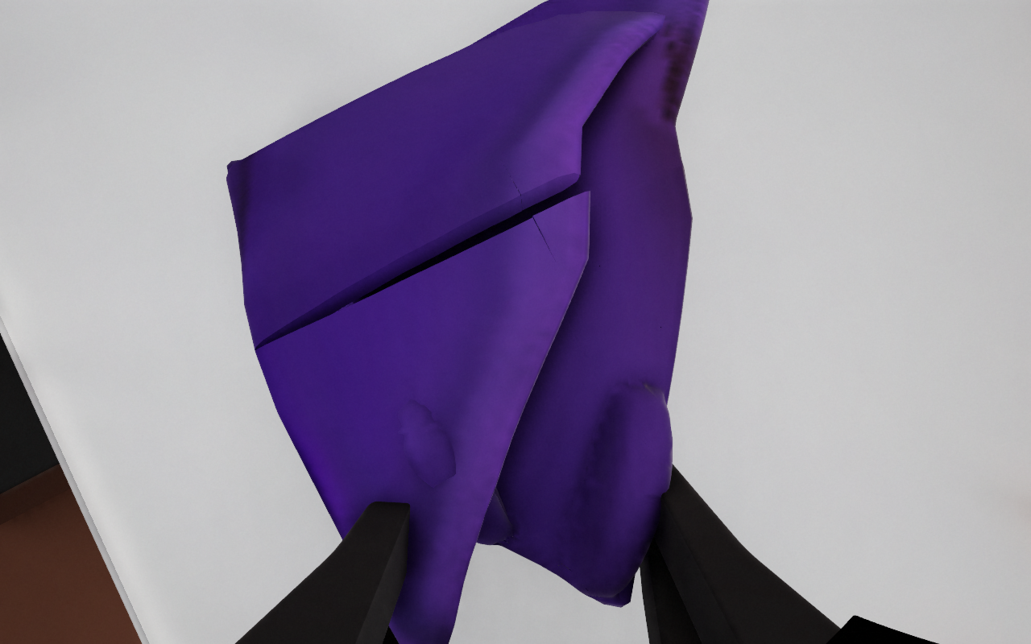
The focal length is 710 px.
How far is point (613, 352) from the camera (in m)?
0.119
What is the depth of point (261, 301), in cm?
11.6
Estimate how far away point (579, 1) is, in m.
0.155
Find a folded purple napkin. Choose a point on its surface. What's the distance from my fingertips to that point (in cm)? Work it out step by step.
Where the fingertips would meet: pixel (534, 471), depth ~ 12.9 cm
Folded purple napkin: pixel (457, 198), depth ~ 11.5 cm
Forward = object depth - fingertip depth = 11.5 - 12.9 = -1.4 cm
Right of the fingertips ~ -1.3 cm
Down from the fingertips ~ -4.7 cm
Total distance = sqrt(forward**2 + right**2 + down**2) = sqrt((-1.4)**2 + (-1.3)**2 + (-4.7)**2) = 5.1 cm
